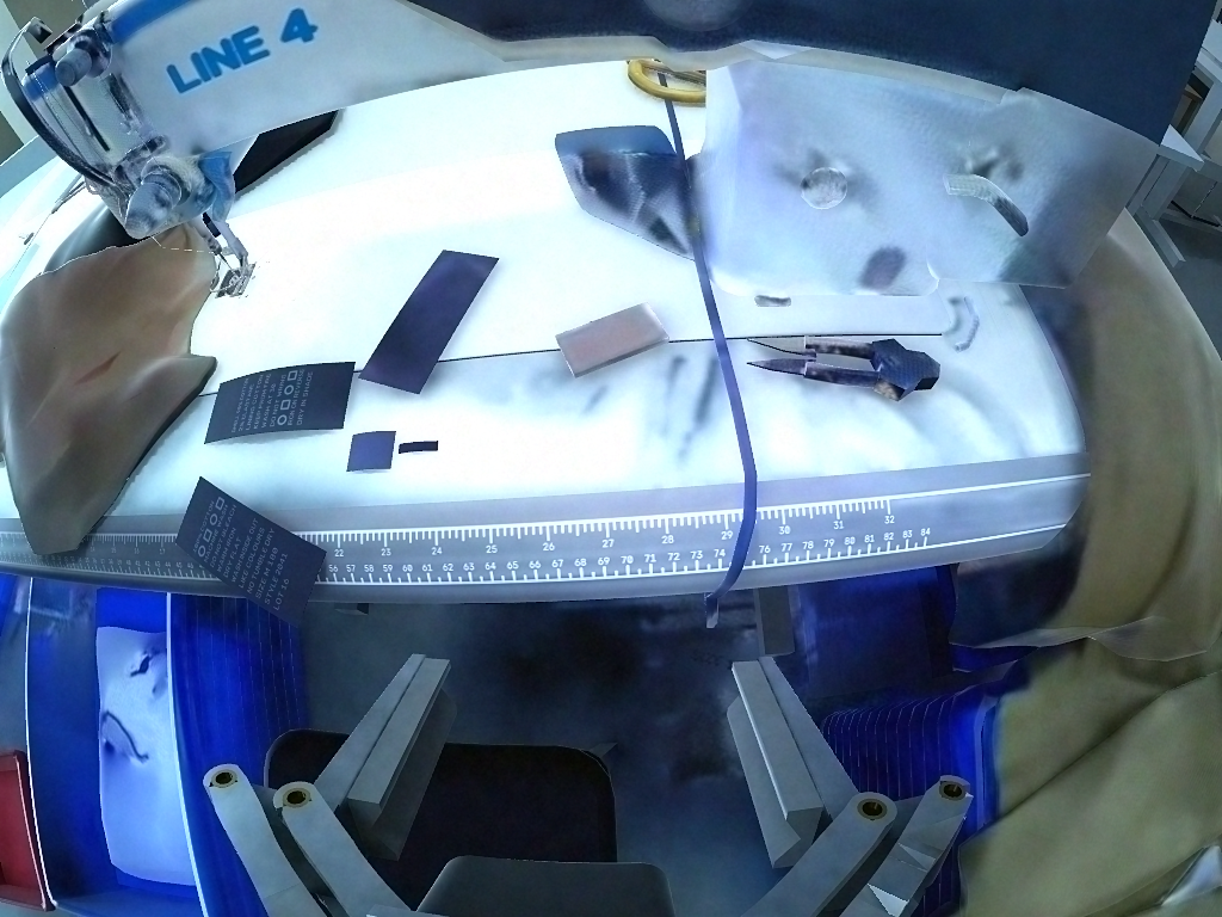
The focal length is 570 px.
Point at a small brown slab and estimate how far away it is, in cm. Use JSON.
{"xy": [637, 332], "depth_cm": 26.7}
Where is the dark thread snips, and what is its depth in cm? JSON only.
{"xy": [889, 371], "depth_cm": 24.2}
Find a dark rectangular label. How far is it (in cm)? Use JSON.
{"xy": [289, 567], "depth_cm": 23.3}
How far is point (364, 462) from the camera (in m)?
0.250
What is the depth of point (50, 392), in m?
0.256
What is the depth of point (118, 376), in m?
0.277
